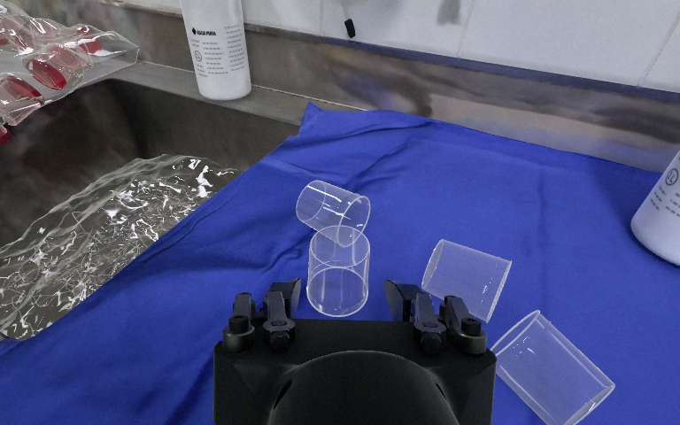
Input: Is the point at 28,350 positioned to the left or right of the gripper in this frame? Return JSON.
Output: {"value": "left"}
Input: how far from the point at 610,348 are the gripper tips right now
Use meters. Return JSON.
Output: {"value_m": 0.204}
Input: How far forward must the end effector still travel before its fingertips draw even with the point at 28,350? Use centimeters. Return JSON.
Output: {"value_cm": 0.7}
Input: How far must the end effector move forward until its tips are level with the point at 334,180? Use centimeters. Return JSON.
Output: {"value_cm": 18.3}
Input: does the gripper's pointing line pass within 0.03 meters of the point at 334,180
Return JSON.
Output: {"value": false}
